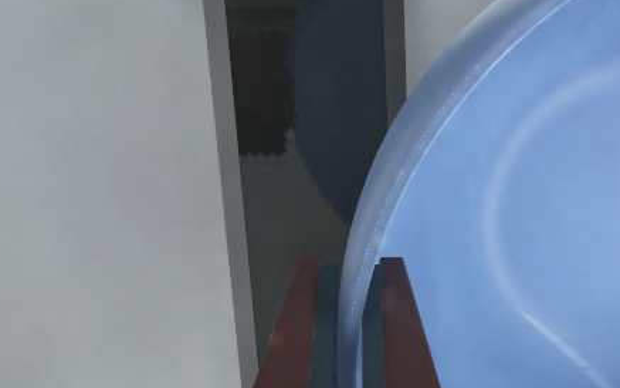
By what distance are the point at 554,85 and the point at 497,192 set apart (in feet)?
0.091

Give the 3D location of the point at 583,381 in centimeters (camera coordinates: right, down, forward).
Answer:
(6.8, 4.6, 21.7)

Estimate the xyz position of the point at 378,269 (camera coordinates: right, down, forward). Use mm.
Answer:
(12, 13, 154)

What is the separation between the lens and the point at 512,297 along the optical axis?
0.213 metres

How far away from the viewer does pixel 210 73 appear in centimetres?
22.8

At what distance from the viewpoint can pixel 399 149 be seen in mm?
130

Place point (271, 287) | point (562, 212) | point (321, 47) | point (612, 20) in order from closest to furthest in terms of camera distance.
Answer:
1. point (612, 20)
2. point (562, 212)
3. point (321, 47)
4. point (271, 287)

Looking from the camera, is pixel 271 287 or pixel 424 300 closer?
pixel 424 300

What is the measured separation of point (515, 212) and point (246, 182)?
73 millimetres

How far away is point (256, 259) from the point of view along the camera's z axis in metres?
0.246

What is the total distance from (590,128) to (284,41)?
8.0 centimetres

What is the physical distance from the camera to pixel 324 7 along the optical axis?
22.5 cm

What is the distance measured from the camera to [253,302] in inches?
9.85

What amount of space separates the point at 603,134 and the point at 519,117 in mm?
21

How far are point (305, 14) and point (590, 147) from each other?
3.09 inches

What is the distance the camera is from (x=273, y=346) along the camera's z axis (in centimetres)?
12.8

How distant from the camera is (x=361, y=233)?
0.439 feet

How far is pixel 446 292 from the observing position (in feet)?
0.672

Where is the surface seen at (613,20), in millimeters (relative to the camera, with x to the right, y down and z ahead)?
(65, -37, 186)

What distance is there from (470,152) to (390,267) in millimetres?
55

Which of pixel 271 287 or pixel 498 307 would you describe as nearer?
pixel 498 307

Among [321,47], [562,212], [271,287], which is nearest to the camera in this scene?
[562,212]

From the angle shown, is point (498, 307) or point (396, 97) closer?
point (498, 307)
